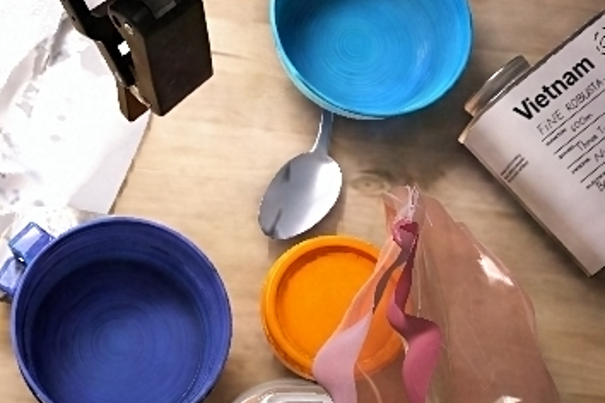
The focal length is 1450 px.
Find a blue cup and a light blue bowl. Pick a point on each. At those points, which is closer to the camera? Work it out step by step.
Blue cup: at (110, 311), depth ~ 75.5 cm
Light blue bowl: at (358, 55), depth ~ 84.0 cm
Depths: 75.5 < 84.0
Closer: blue cup
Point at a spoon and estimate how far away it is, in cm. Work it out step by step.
Pixel: (294, 188)
Edge pixels: (284, 163), (336, 200)
Size in pixels = sqrt((336 - 284)**2 + (200 - 163)**2) = 64 px
True size ~ 3.6 cm
Distance from the camera = focal length * true size / size in pixels = 1450 * 3.6 / 64 = 81.6 cm
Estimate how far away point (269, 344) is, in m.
0.779
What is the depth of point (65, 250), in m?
0.734
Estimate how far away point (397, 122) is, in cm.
83.6
